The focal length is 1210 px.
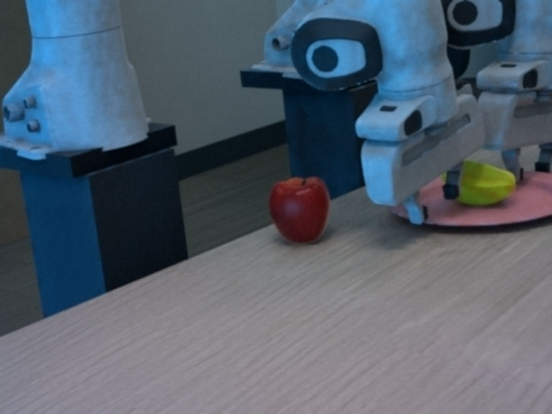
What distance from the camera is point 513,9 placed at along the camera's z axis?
1537 millimetres

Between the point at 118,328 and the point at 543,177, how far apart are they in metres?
0.64

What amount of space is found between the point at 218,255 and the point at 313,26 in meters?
0.30

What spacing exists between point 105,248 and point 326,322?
363mm

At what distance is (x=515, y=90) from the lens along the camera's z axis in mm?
1517

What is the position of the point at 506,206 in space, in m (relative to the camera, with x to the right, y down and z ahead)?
(0.290, 0.000, 1.518)

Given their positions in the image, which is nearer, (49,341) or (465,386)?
(465,386)

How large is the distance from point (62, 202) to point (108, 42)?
8.03 inches

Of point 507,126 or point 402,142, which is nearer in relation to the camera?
point 402,142

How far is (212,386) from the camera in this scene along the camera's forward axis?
3.586 feet

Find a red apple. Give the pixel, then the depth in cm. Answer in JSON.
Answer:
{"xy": [298, 199], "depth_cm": 144.2}

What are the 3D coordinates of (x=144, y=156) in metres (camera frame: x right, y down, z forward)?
(-0.163, -0.063, 1.502)

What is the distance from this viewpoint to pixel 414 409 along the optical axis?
1.00 meters

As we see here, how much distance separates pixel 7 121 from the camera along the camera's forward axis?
150.4 centimetres

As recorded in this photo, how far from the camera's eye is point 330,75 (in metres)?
1.38

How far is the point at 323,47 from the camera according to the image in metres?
1.37

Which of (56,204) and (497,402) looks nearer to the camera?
(497,402)

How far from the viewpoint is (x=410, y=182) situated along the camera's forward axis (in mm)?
1393
